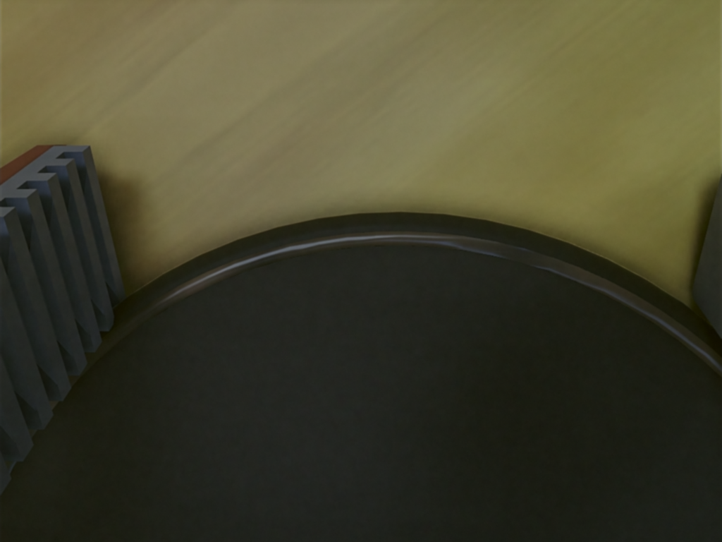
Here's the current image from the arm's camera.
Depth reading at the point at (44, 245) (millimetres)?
I'd estimate 62 millimeters.
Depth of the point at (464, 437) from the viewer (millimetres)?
Close to 75 millimeters.
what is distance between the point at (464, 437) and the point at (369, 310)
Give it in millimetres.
I get 18 millimeters.
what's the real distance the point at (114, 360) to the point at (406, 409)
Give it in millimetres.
Close to 34 millimeters.
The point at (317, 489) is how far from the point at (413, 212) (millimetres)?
It's about 33 millimeters.
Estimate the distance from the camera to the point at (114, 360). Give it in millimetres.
Its depth is about 77 millimeters.
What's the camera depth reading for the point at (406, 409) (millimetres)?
About 75 millimeters from the camera.
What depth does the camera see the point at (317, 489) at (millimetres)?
It's roughly 76 millimeters from the lens.
